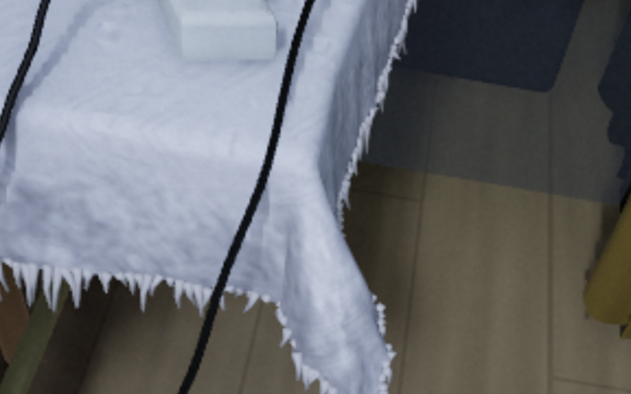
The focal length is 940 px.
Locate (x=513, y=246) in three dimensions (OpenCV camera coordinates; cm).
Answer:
(28.2, 7.0, 132.1)

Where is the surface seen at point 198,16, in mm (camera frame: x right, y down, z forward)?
(-49, -76, 403)

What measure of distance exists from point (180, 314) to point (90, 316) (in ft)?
0.362

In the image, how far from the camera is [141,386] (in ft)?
3.747

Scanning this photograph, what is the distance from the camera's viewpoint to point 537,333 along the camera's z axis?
1.227 m

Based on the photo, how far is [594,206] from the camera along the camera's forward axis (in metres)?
1.380

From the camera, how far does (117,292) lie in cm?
122.7

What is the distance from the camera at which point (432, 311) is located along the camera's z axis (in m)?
1.239

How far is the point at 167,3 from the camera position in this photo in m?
0.418

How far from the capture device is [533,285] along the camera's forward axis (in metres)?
1.278

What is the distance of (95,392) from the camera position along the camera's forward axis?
113.3 centimetres
